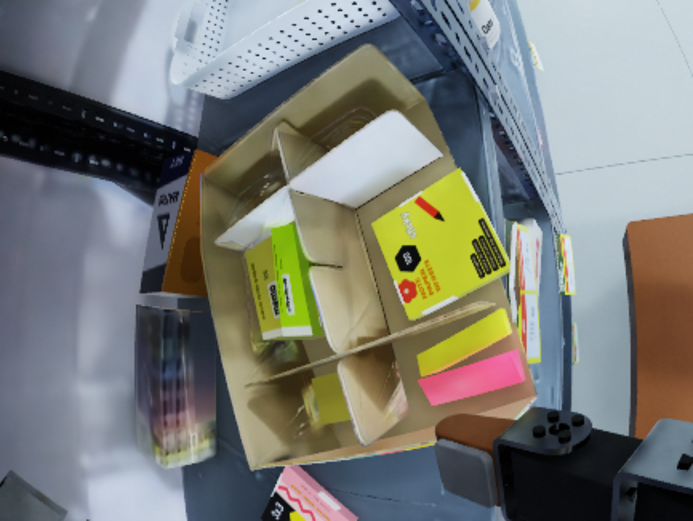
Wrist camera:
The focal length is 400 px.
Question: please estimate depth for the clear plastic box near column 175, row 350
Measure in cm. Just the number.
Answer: 36.1

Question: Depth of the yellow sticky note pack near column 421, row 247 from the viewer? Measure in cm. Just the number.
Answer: 27.3

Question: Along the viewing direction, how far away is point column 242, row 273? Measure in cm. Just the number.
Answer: 30.4

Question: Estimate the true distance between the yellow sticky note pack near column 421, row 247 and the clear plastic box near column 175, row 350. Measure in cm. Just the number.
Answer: 25.5

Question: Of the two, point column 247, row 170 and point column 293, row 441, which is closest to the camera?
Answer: point column 293, row 441

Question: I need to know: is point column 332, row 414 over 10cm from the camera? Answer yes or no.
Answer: Yes.

